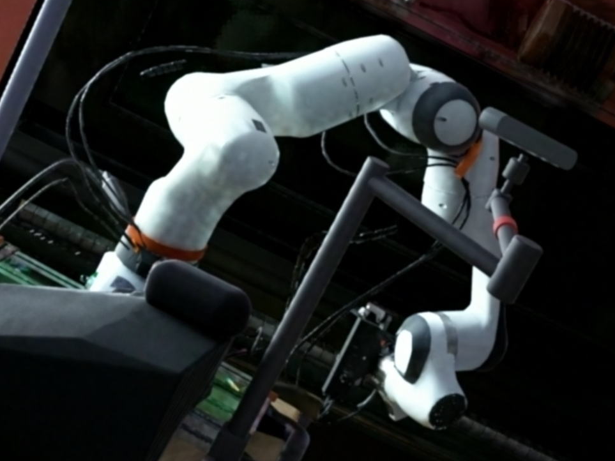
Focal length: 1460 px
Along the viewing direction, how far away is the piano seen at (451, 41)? 2.76 metres.
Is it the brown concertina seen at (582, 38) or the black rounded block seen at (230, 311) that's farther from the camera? The brown concertina.
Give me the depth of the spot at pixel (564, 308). 2.90 metres.
